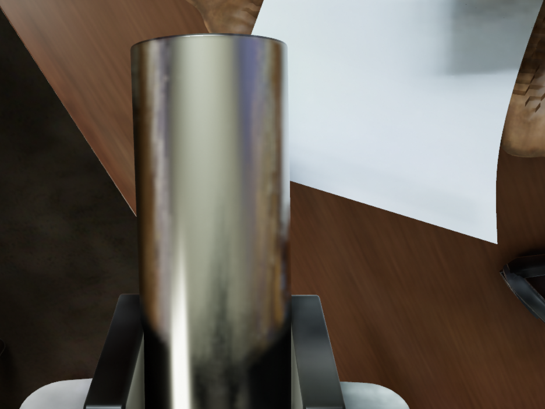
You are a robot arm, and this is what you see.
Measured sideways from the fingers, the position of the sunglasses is 120 mm to the right.
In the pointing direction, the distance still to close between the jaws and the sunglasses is 99 mm.
